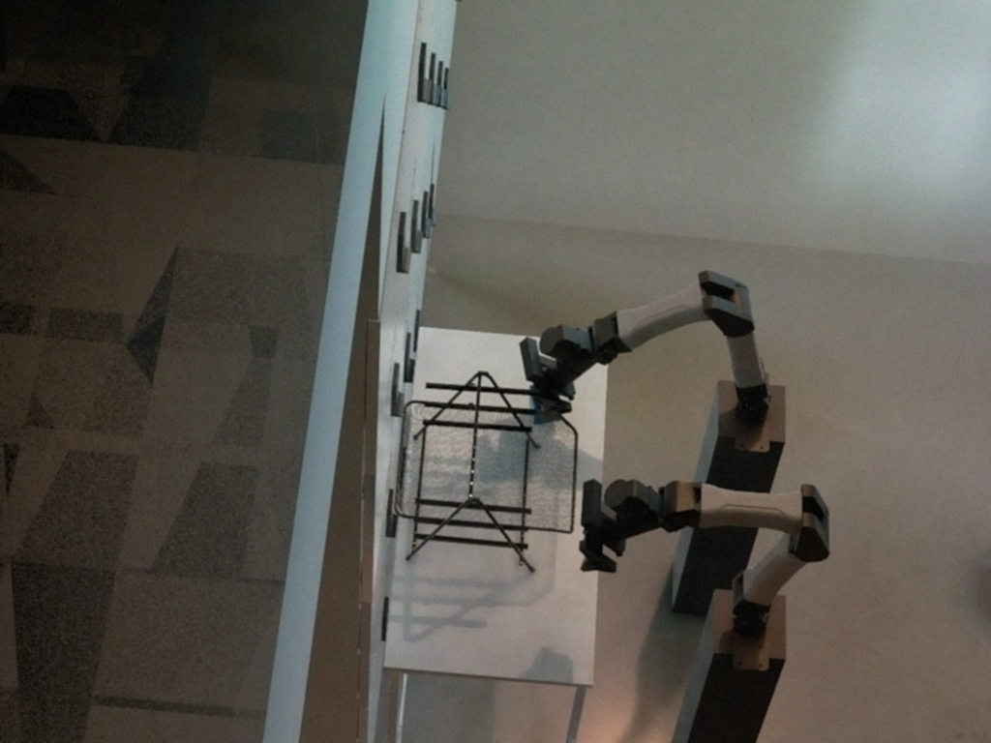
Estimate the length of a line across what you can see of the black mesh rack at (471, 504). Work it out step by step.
Actual size ≈ 31.5 cm
Edge pixels: (481, 545), (496, 384)
Size in the image = √((496 − 481)² + (545 − 384)²) = 162 px
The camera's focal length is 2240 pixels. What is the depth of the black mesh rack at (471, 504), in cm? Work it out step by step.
Depth = focal length × actual size ÷ size in the image = 2240 × 31.5 ÷ 162 = 435.6 cm
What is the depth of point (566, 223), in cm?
586.1
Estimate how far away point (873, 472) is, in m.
5.477
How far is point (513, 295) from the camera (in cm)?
571.8
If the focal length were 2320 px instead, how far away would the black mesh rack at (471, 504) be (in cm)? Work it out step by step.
Depth = focal length × actual size ÷ size in the image = 2320 × 31.5 ÷ 162 = 451.1 cm
